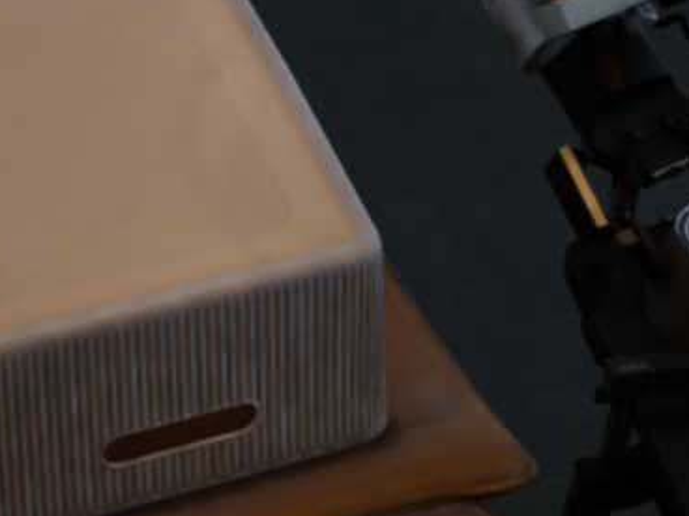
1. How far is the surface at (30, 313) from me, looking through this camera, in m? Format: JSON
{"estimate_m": 2.23}
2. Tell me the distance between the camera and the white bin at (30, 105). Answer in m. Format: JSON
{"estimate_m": 2.35}
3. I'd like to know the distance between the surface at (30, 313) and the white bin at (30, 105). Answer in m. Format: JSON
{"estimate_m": 0.17}
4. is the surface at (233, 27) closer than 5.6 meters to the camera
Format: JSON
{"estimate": true}
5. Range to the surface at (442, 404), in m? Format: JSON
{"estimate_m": 2.41}
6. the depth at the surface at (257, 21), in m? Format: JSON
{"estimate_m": 2.41}
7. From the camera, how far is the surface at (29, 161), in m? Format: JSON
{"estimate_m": 2.31}
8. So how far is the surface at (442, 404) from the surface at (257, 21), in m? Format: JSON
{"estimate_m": 0.27}
